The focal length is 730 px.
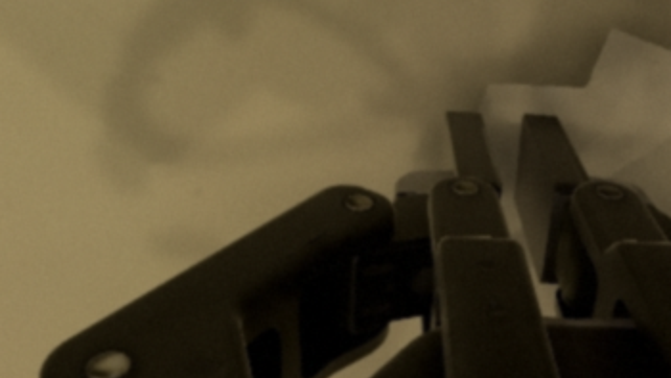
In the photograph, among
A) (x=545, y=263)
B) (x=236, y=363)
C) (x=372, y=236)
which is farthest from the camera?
(x=545, y=263)

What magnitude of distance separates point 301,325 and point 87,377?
1.80 inches

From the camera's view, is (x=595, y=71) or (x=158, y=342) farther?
(x=595, y=71)

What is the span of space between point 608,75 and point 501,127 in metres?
0.027

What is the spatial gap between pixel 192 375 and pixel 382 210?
1.74 inches

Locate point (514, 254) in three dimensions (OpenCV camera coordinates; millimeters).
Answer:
(25, 9, 100)

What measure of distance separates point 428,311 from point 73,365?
60mm

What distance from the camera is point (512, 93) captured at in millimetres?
165

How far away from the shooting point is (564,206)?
0.436ft

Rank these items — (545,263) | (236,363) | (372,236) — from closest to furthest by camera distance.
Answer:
(236,363)
(372,236)
(545,263)

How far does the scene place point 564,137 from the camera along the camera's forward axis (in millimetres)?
153

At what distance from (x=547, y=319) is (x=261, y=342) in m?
0.042

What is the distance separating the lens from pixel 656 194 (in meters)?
0.161

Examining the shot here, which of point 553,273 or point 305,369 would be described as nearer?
point 305,369

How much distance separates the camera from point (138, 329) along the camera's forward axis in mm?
94

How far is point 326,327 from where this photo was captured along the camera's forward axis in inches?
5.08

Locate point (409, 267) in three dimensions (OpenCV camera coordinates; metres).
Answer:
(0.012, 0.013, 0.122)

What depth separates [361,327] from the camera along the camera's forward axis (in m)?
0.125

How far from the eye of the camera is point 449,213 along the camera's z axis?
11.7 cm

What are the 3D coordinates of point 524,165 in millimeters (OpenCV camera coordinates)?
(43, -5, 162)

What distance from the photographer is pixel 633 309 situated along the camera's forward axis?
0.311 feet

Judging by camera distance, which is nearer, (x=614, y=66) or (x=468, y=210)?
(x=468, y=210)
